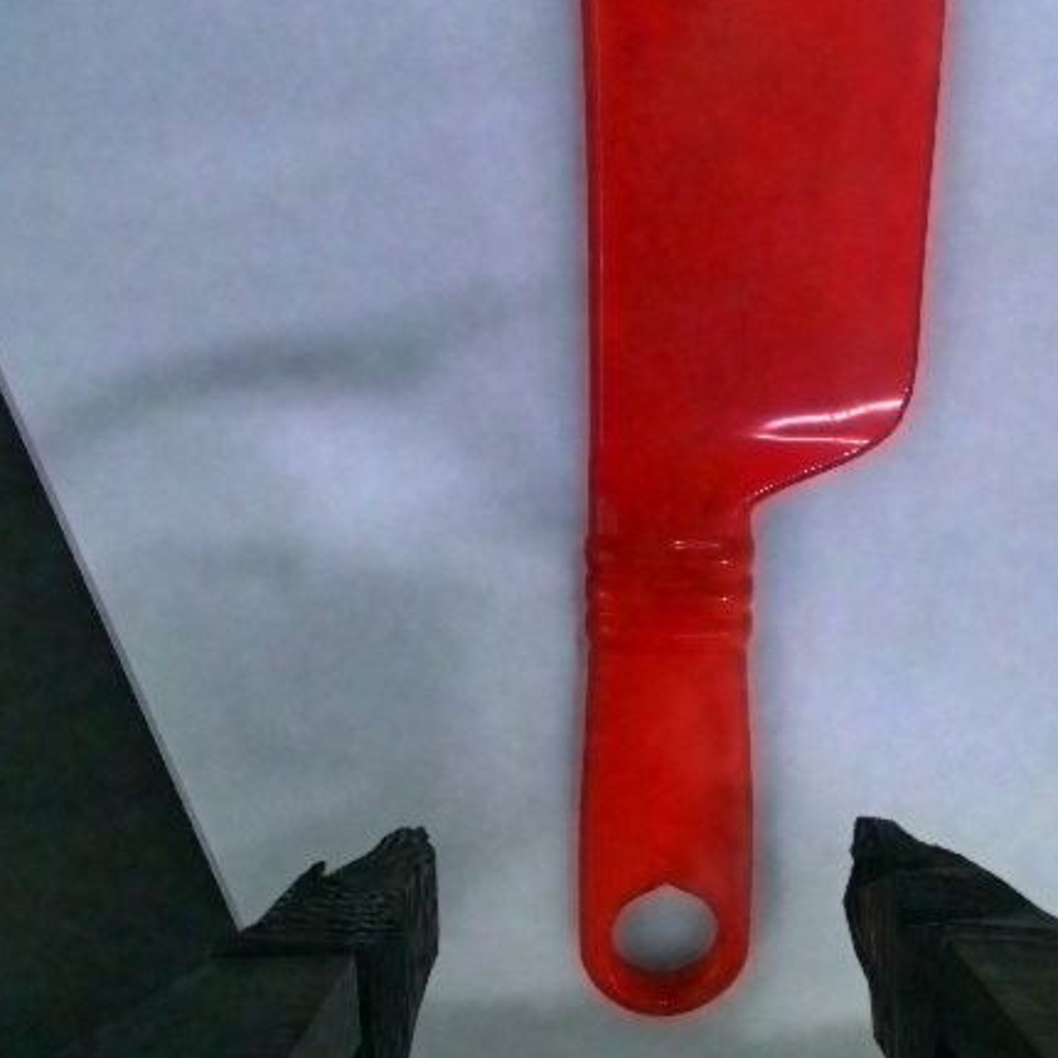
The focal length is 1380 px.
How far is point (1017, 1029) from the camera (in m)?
0.10
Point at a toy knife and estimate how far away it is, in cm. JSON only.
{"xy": [815, 153], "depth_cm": 15.5}
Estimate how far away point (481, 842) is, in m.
0.20
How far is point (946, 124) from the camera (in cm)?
15.9
